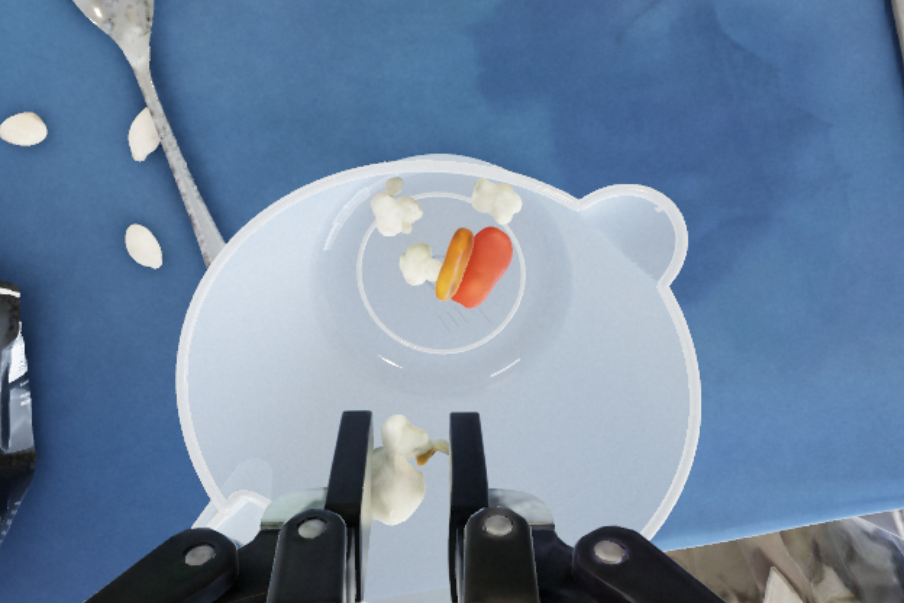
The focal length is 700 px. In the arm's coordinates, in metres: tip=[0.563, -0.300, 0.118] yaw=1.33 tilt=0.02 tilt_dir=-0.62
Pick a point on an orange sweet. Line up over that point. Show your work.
Orange sweet: pixel (444, 280)
Where the gripper would land: (421, 274)
Gap right in the picture ≈ 0.009 m
Gap up in the picture ≈ -0.001 m
Picture right, in the arm's axes = (cos(yaw), sin(yaw)) = (cos(1.33), sin(1.33)) = (0.238, 0.971)
Picture up, in the arm's axes = (-sin(yaw), cos(yaw)) = (-0.971, 0.238)
Move = gap right × picture right + gap up × picture up = 0.009 × (0.238, 0.971) + (-0.001) × (-0.971, 0.238) = (0.003, 0.009) m
New position = tip + move = (0.563, -0.300) + (0.003, 0.009) = (0.566, -0.291) m
Length of the move = √(0.003² + 0.009²) = 0.009 m
Lined up before moving (within 0.02 m)? 0.009 < 0.02, so yes
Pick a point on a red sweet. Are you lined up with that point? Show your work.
Red sweet: pixel (483, 276)
Where the gripper would land: (421, 274)
Gap right in the picture ≈ 0.025 m
Gap up in the picture ≈ -0.002 m
Picture right, in the arm's axes = (cos(yaw), sin(yaw)) = (cos(1.33), sin(1.33)) = (0.238, 0.971)
Picture up, in the arm's axes = (-sin(yaw), cos(yaw)) = (-0.971, 0.238)
Move = gap right × picture right + gap up × picture up = 0.025 × (0.238, 0.971) + (-0.002) × (-0.971, 0.238) = (0.008, 0.024) m
New position = tip + move = (0.563, -0.300) + (0.008, 0.024) = (0.571, -0.276) m
Length of the move = √(0.008² + 0.024²) = 0.025 m
Lined up (within 0.02 m)? 0.025 ≥ 0.02, so no
